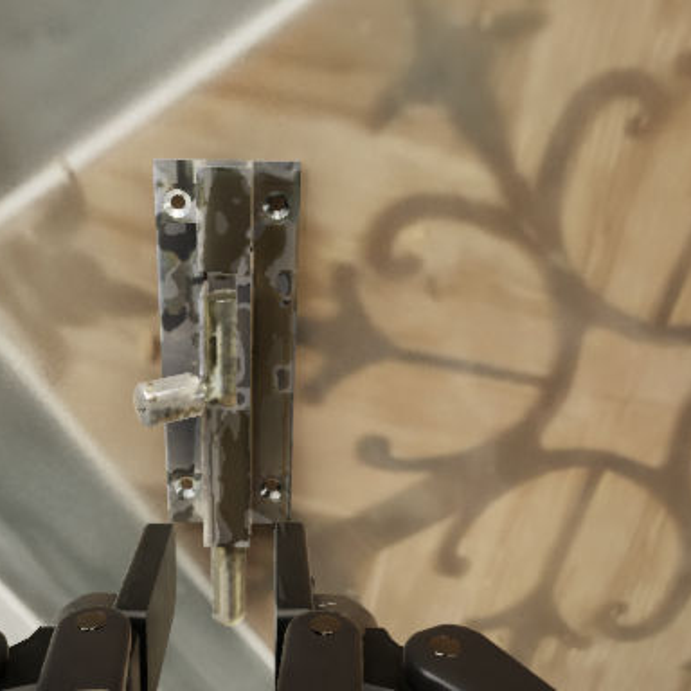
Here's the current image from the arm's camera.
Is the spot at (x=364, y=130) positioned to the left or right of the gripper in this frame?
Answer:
right
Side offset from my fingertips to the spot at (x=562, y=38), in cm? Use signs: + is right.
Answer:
7
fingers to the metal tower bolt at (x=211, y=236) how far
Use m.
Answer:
0.07
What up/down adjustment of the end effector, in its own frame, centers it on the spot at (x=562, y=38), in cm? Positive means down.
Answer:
-11
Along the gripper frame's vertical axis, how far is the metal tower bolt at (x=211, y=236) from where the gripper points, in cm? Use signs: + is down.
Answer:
-7
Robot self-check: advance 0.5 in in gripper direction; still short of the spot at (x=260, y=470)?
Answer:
yep
